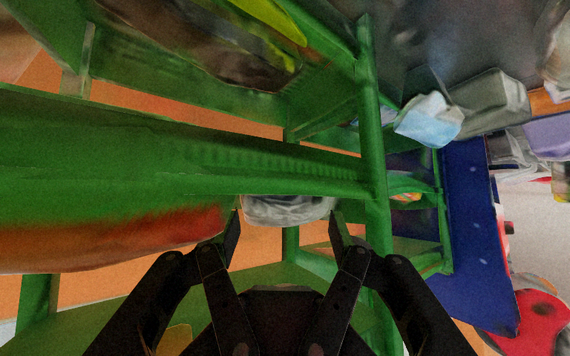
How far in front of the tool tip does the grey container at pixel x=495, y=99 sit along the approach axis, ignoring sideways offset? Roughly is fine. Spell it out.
Sixteen centimetres.
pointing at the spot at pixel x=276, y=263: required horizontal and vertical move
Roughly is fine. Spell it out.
Left: one centimetre; down: fifteen centimetres.
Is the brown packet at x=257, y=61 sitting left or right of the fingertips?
Left.
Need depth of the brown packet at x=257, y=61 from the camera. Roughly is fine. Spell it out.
Twenty-one centimetres.
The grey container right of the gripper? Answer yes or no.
Yes.
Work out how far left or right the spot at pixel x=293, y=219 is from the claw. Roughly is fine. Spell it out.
Right: one centimetre.
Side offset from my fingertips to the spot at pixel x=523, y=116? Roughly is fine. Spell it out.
Right: thirty-nine centimetres.
